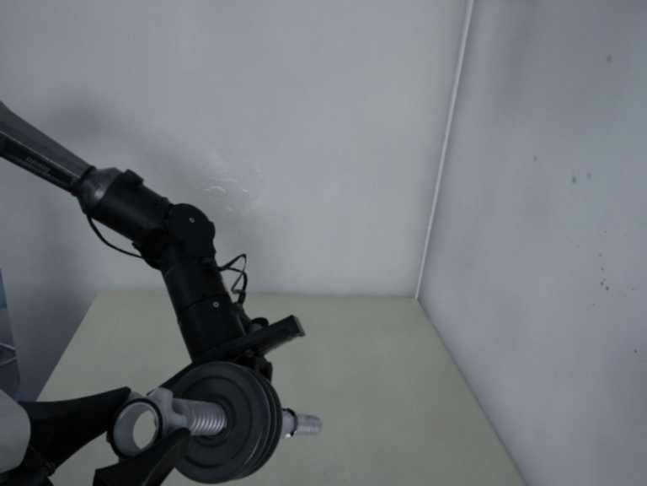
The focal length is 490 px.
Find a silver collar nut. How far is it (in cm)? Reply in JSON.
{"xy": [121, 419], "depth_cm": 31.4}
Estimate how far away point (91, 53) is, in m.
0.877
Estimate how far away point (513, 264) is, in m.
0.739
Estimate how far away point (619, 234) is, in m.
0.529
